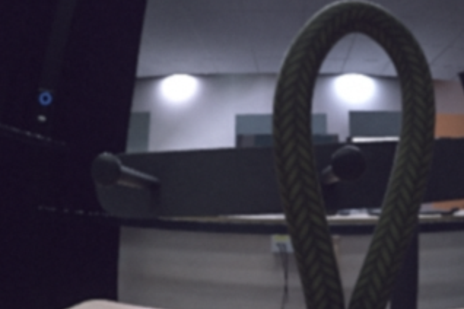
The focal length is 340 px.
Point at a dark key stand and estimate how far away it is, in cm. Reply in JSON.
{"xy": [200, 181], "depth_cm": 12.3}
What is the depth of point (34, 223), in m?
1.127
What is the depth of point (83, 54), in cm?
133.9
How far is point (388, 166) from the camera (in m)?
0.124
